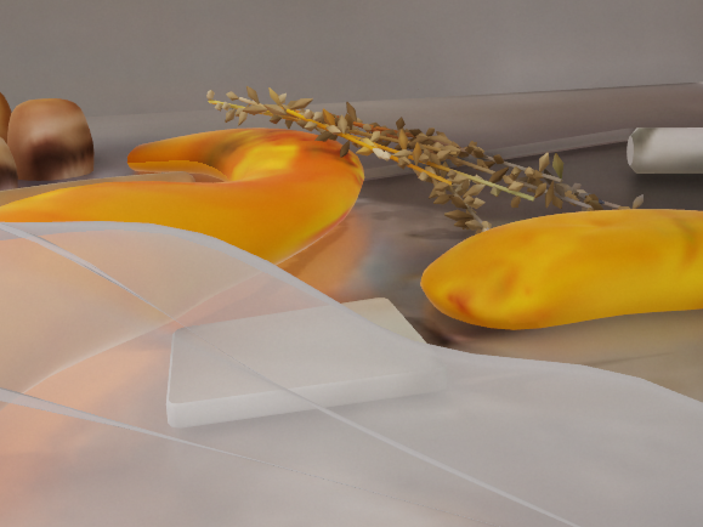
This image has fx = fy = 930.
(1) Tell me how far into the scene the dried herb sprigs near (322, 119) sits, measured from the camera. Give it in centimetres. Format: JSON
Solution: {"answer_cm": 49}
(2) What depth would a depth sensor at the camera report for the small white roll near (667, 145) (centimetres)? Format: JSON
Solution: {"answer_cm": 52}
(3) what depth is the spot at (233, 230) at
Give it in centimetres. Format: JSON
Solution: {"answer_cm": 34}
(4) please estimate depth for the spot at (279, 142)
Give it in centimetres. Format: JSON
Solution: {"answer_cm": 47}
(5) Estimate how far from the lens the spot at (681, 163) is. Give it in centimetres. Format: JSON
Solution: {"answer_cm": 52}
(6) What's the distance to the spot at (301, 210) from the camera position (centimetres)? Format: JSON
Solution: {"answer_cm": 37}
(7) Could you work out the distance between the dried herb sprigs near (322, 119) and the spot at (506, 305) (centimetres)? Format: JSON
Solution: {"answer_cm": 20}
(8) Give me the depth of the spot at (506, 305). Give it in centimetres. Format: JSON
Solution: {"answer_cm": 33}
